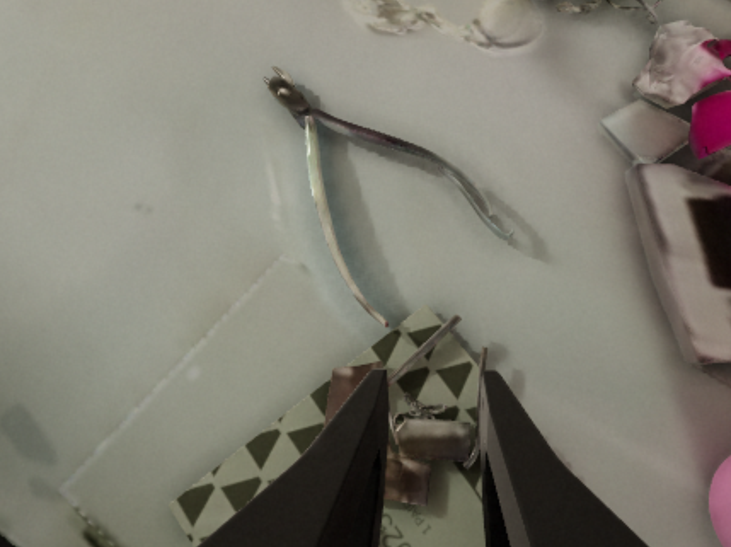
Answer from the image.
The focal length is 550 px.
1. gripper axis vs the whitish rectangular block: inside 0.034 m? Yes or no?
no
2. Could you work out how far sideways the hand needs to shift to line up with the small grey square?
Measured sideways from the fingers, the position of the small grey square is 0.071 m to the right.
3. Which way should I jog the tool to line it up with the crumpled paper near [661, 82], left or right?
To reach the crumpled paper, the hand has to go right.
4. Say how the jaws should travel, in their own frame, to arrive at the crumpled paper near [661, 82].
Using the gripper's own axes, the move from the fingertips to the crumpled paper near [661, 82] is 0.079 m to the right, 0.035 m up and 0.116 m forward.
